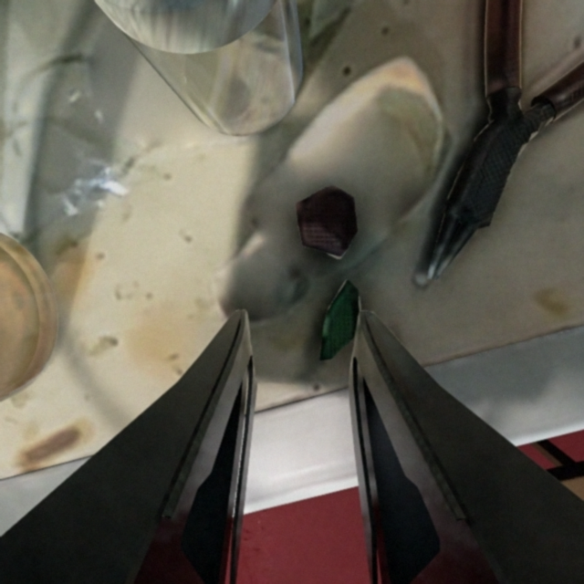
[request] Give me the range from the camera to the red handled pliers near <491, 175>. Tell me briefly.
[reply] 107 millimetres.
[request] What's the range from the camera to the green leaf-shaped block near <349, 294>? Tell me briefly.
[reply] It's about 113 millimetres away.
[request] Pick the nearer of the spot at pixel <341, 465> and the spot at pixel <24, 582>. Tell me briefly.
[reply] The spot at pixel <24, 582> sits closer.
